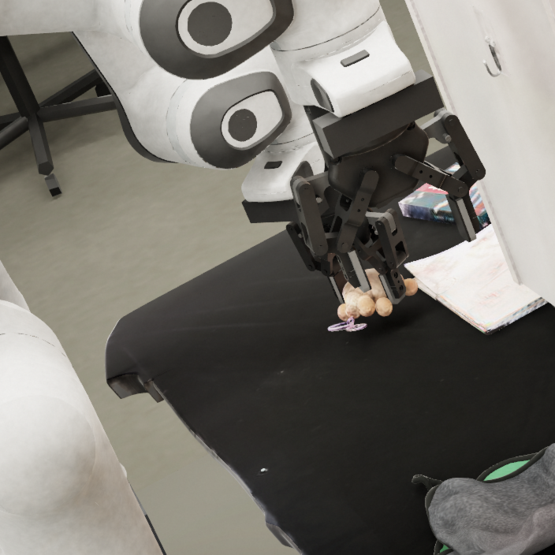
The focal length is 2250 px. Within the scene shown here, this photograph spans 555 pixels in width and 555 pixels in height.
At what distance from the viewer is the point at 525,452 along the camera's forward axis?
2.062 metres

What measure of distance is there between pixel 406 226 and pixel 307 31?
3.254 ft

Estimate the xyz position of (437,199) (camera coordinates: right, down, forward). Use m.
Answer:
(0.185, -0.090, 2.601)

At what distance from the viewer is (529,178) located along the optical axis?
205.3 centimetres

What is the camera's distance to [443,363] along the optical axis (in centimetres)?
227.9

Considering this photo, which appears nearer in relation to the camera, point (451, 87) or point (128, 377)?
point (451, 87)

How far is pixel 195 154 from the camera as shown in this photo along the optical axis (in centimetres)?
222.8

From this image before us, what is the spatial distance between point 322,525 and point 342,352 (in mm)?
339

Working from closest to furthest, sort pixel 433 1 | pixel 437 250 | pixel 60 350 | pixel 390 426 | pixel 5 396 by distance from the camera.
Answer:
pixel 5 396
pixel 60 350
pixel 433 1
pixel 390 426
pixel 437 250

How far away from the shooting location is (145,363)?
2559 mm

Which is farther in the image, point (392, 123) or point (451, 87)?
point (451, 87)

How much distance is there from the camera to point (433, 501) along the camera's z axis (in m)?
2.014

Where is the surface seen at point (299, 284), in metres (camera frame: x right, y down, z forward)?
(0.026, 0.009, 2.587)

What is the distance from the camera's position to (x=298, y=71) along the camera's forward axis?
165.3cm

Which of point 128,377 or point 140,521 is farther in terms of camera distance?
point 128,377

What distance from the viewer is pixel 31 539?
5.491 ft

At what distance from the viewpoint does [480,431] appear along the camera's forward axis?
212.8 centimetres

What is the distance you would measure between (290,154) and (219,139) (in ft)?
0.329

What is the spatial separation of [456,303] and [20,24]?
806mm

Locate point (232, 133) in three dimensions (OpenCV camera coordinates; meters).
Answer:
(-0.044, -0.141, 2.216)

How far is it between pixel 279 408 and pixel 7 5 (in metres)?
0.763

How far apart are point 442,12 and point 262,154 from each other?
12.85 inches

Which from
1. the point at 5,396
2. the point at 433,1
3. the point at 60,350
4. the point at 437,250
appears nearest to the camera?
the point at 5,396
